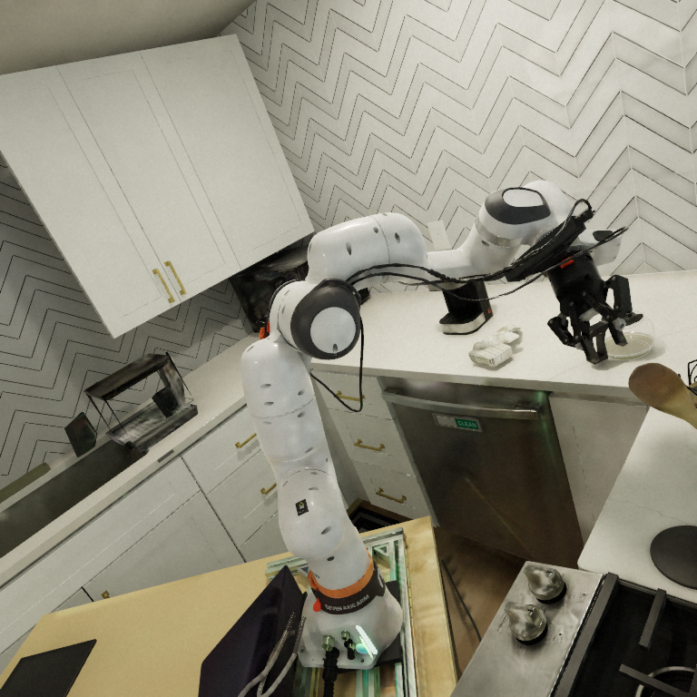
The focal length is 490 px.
Tell me how far into the scene the range knob located at (x=535, y=620) sits, measured from the camera. 2.3 ft
Please tell me whether the wooden spoon located at (x=661, y=390) or the stovetop grate located at (x=563, y=688) is farther from the camera. the wooden spoon
Of the spot at (x=692, y=211) and the spot at (x=157, y=228), which is a longer way from the camera? the spot at (x=157, y=228)
how far apart the range knob located at (x=535, y=620) and the stovetop grate located at (x=563, y=688) 0.3 ft
